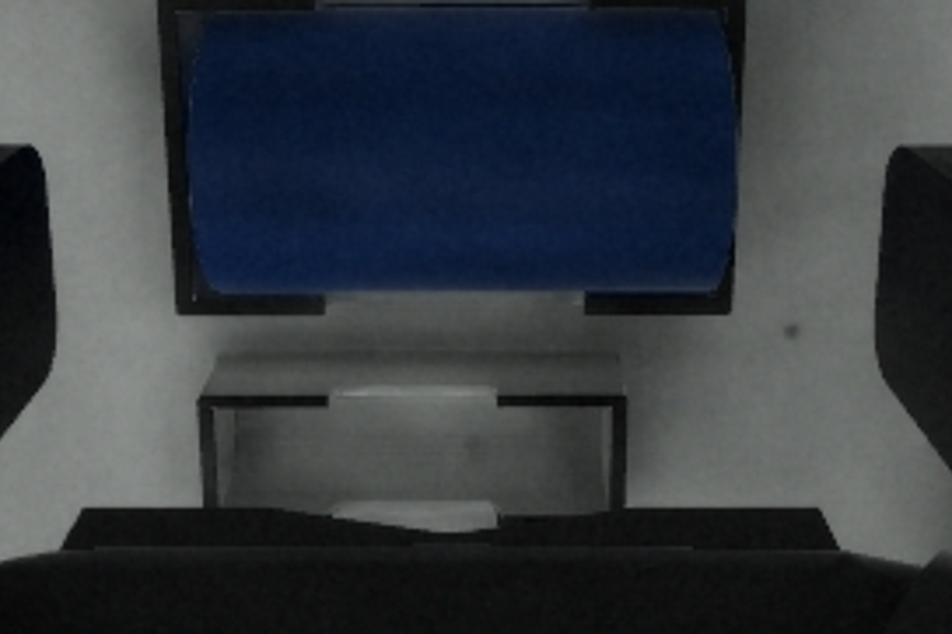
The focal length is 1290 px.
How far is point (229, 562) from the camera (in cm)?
4.8
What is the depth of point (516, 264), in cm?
14.0
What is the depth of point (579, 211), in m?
0.136
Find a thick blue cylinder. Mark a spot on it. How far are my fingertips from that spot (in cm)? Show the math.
Where the fingertips would meet: at (464, 242), depth ≈ 12.0 cm
Thick blue cylinder: at (642, 176), depth ≈ 13.5 cm
Ahead = object depth - fingertip depth = 13.5 - 12.0 = 1.5 cm
Right of the fingertips ≈ 1.8 cm
Down from the fingertips ≈ -0.6 cm
Straight-line distance = √(ahead² + right² + down²) = √(1.5² + 1.8² + (-0.6)²) = 2.4 cm
